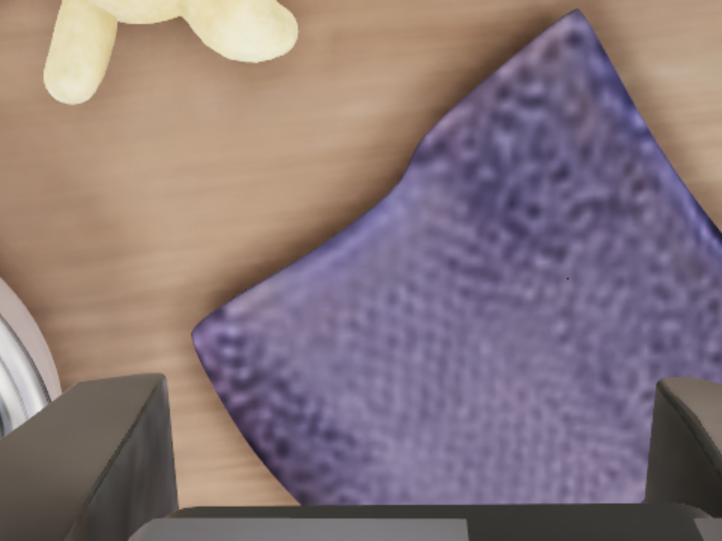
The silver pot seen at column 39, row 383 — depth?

17.9 centimetres.

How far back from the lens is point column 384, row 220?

19.5 centimetres.

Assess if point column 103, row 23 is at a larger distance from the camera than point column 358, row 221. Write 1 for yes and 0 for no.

0

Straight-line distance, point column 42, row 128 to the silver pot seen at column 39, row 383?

5.3 centimetres.

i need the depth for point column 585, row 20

18.7 centimetres.

